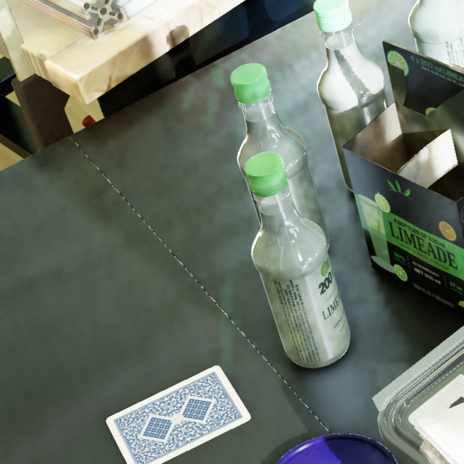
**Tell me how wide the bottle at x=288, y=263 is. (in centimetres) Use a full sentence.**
The bottle at x=288, y=263 is roughly 4.7 cm across.

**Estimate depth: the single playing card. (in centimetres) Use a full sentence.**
Judging by eye, the single playing card is 106.1 cm from the camera.

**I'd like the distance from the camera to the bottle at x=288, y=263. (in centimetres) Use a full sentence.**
The camera depth at the bottle at x=288, y=263 is 100.0 cm.

